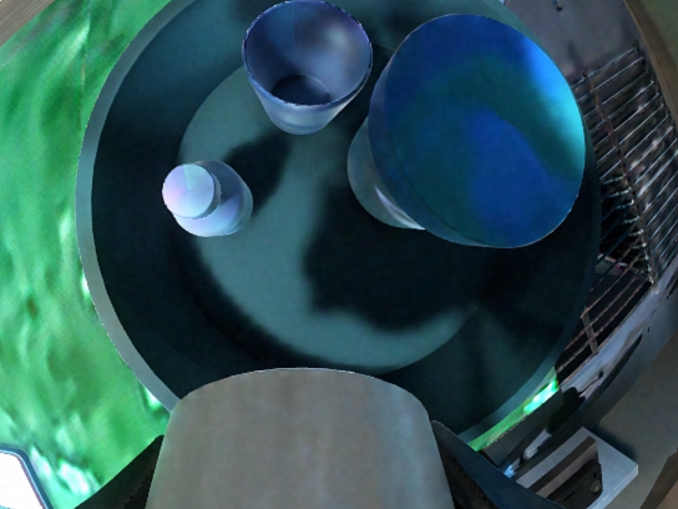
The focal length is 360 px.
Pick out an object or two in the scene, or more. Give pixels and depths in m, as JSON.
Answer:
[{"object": "blue lid", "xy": [465, 112], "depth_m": 0.107}, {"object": "small flask", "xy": [223, 196], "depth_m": 0.143}, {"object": "metal grate", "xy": [649, 255], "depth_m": 0.979}, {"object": "blue cup", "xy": [293, 51], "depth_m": 0.175}]

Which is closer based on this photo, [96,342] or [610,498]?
[96,342]

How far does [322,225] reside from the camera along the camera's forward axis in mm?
211

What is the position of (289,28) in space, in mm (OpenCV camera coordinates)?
(-21, -110, 152)

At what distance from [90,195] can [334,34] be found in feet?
0.44

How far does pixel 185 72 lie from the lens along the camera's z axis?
0.16 m

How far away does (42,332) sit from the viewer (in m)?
0.19

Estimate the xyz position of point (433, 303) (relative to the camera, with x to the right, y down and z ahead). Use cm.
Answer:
(6.0, 3.1, 22.6)

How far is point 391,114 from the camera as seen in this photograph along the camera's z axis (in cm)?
10.4

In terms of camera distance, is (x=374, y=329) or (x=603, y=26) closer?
(x=374, y=329)

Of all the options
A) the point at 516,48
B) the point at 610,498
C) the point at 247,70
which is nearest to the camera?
the point at 516,48

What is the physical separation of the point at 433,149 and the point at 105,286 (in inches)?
5.41

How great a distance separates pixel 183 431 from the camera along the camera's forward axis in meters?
0.06

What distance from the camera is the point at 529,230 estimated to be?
11.3 centimetres

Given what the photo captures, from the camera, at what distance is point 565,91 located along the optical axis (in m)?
0.11

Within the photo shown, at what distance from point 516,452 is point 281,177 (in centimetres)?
116.4

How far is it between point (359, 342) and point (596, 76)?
132.5 cm

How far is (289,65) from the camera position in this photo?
0.617ft
